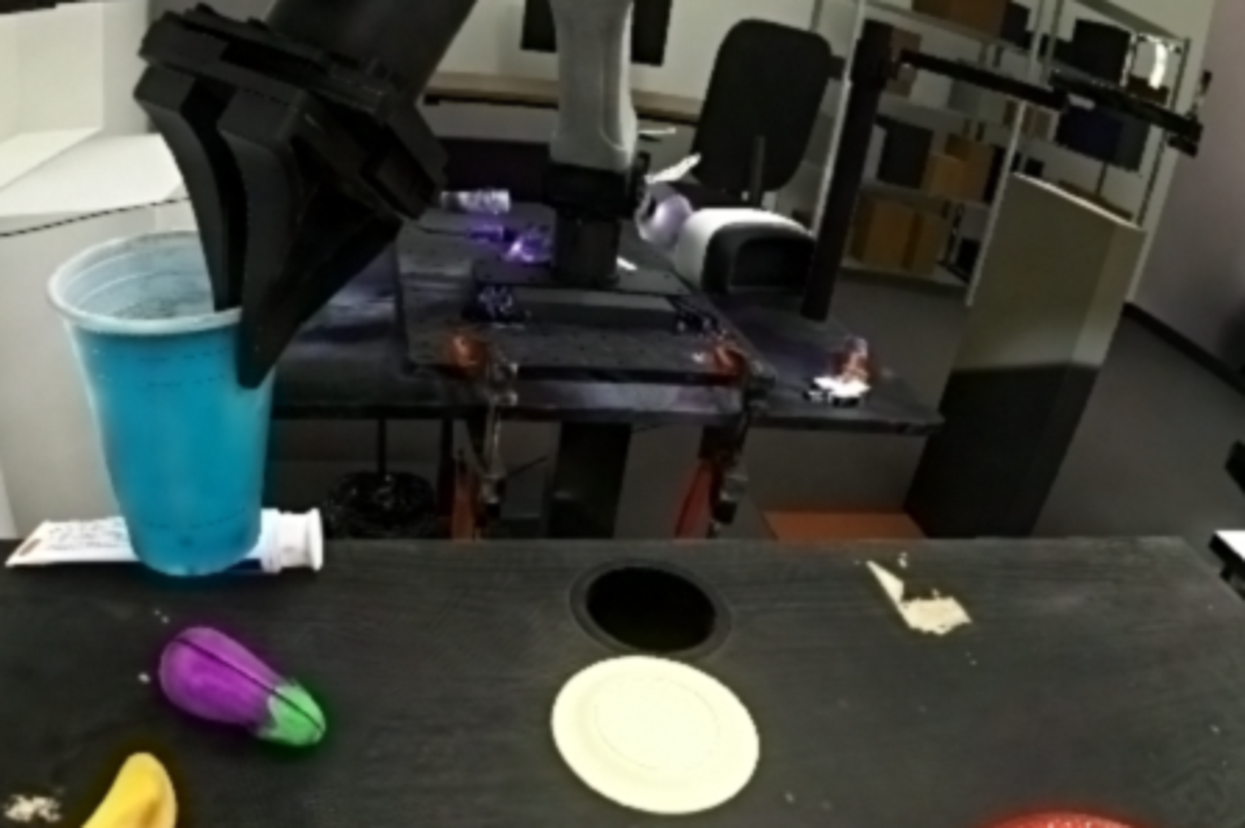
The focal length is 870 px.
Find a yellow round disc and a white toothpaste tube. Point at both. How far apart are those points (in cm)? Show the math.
Yellow round disc: at (657, 723), depth: about 38.1 cm
White toothpaste tube: at (56, 537), depth: about 42.6 cm
Gap across the image: about 32.7 cm
Depth gap = 42.6 - 38.1 = 4.5 cm
Total distance = sqrt(gap across the image^2 + depth gap^2) = sqrt(32.7^2 + 4.5^2) = 33.0 cm
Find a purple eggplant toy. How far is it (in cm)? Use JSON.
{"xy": [293, 718], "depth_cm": 33.9}
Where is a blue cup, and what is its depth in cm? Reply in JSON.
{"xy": [154, 323], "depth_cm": 25.4}
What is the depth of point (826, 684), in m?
0.42
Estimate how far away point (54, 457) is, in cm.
131.0
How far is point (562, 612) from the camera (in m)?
0.45
